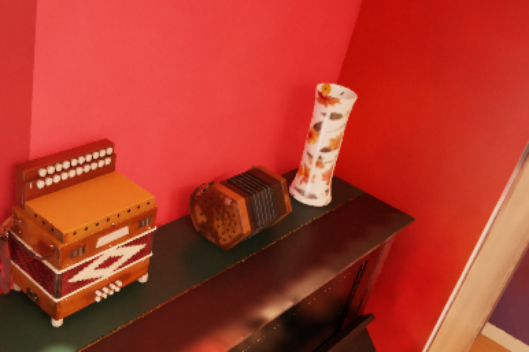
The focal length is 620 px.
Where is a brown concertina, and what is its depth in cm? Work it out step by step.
Position in the image: (235, 207)
Opposite edges: (195, 227), (284, 179)
Apparent size = sqrt((284 - 195)^2 + (227 - 179)^2) = 101 px
Physical size ≈ 26.3 cm
Distance = focal length * physical size / apparent size = 620 * 26.3 / 101 = 161.4 cm
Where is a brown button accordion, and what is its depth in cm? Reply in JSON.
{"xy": [63, 263], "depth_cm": 115.7}
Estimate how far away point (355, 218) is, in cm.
182.7
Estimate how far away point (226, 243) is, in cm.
155.0
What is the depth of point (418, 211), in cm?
200.9
